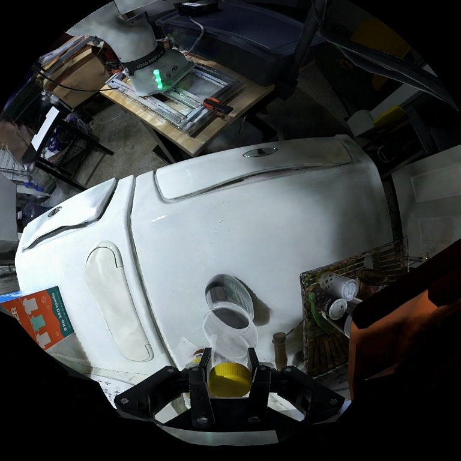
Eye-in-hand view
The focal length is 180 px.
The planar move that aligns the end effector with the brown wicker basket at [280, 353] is seven centimetres to the right and five centimetres down.
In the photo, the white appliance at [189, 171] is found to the left of the gripper.
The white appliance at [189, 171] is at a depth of forty centimetres.
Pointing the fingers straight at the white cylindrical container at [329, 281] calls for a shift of twenty centimetres to the right and four centimetres up.
